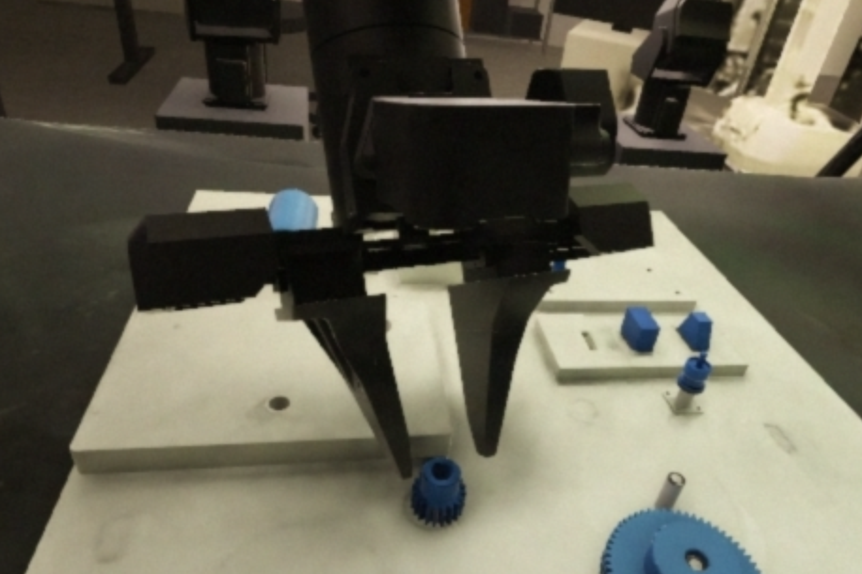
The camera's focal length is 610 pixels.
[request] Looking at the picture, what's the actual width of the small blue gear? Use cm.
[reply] 2 cm
